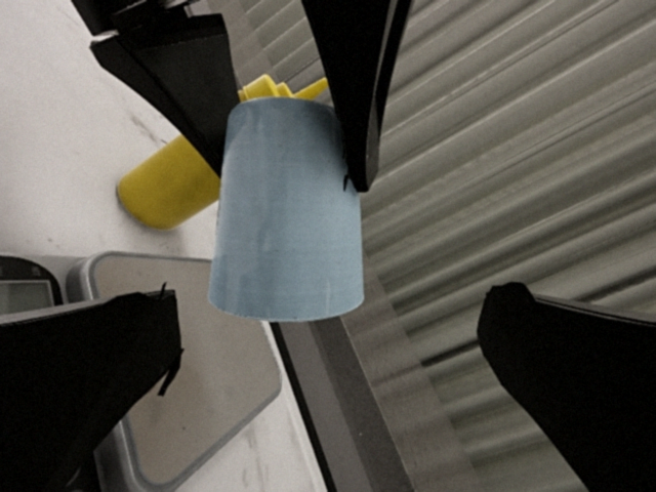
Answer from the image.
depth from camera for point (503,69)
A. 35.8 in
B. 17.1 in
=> A
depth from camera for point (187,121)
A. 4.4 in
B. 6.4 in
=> A
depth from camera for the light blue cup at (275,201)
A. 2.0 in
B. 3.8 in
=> B
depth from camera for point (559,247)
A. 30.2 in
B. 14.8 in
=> A
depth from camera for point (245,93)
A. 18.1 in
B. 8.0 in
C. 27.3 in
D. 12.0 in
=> B
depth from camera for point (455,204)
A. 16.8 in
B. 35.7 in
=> B
